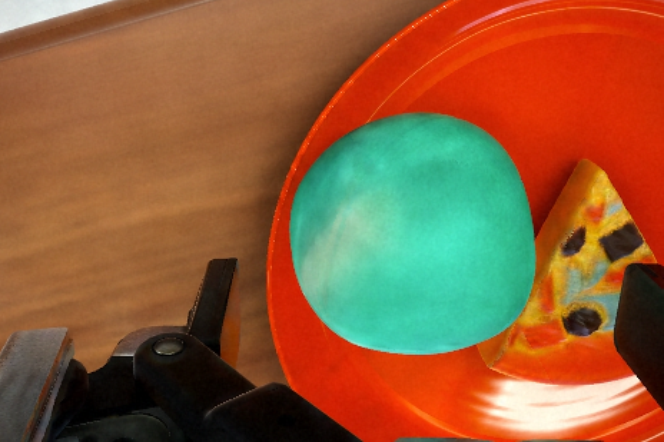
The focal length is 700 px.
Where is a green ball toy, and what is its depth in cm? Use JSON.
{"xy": [385, 221], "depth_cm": 15.8}
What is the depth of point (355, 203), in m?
0.162
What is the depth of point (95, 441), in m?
0.106
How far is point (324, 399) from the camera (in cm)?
22.8
